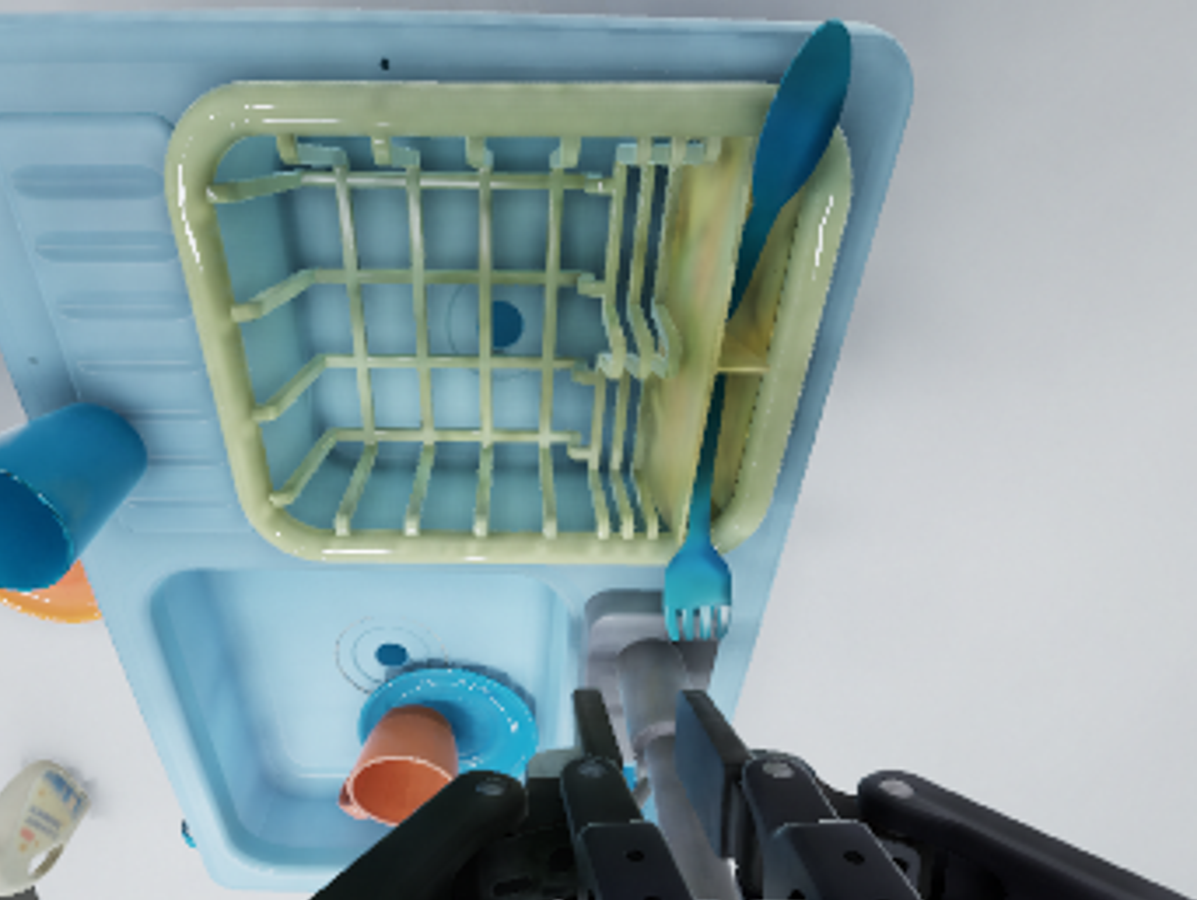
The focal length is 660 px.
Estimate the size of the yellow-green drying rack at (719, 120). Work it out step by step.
True size ~ 17.9 cm
Opposite edges: (196, 320), (818, 326)
Apparent size = sqrt((818 - 196)**2 + (326 - 320)**2) = 622 px
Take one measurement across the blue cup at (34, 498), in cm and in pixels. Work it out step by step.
True size ~ 4.1 cm
Opposite edges: (6, 430), (66, 573)
Apparent size = sqrt((66 - 6)**2 + (573 - 430)**2) = 155 px
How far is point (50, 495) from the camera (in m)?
0.171
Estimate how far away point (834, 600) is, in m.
0.376
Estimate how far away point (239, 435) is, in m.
0.210
